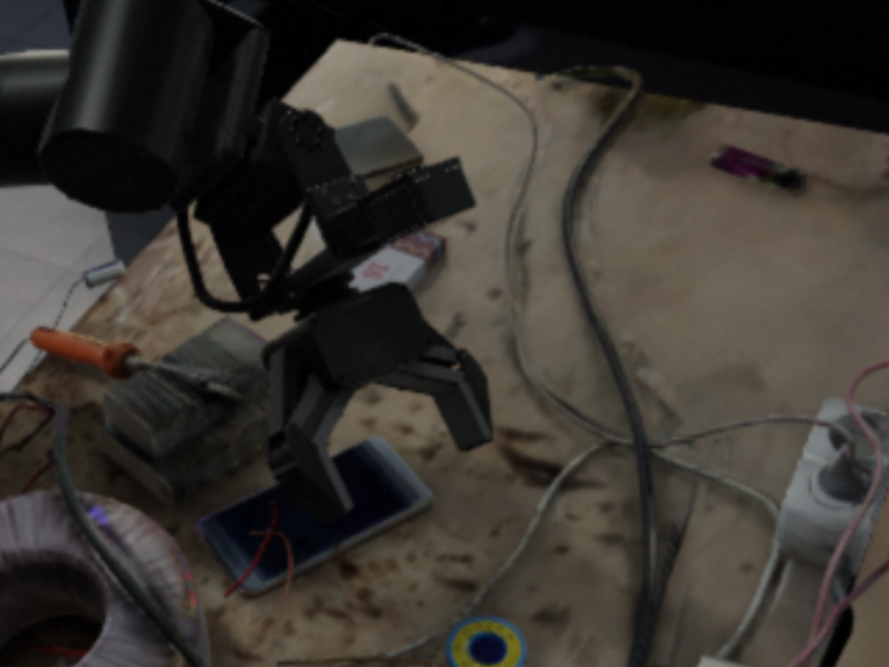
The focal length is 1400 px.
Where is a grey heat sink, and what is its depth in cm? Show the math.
Position in the image: (139, 424)
Edges: (160, 359), (232, 470)
Span in the image = √((232 − 160)² + (470 − 359)²) = 132 px
Real span ≈ 9.9 cm
Depth = focal length × real span ÷ span in the image = 1400 × 9.9 ÷ 132 = 105.0 cm
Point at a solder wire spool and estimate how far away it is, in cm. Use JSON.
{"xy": [499, 665], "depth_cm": 82.9}
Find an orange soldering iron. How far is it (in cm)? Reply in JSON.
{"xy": [48, 339], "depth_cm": 110.9}
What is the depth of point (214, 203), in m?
0.81
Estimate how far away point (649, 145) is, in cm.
121.8
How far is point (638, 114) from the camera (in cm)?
125.1
